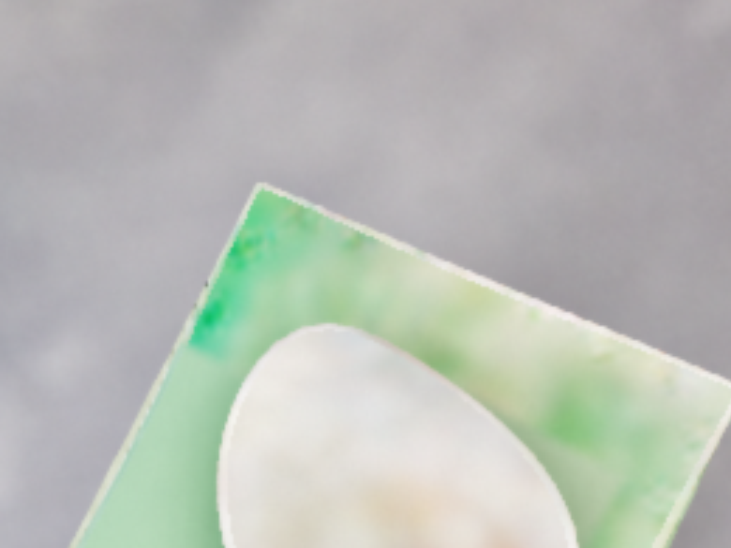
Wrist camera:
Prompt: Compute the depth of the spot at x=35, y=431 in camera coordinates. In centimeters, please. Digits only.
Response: 36.9

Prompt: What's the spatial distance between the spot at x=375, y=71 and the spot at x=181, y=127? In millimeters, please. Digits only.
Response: 37

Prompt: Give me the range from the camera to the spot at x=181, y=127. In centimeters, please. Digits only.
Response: 38.4

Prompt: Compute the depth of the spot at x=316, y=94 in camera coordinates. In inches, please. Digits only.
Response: 15.2

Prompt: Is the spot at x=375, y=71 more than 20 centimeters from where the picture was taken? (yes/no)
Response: Yes

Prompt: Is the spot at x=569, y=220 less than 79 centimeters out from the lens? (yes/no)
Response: Yes

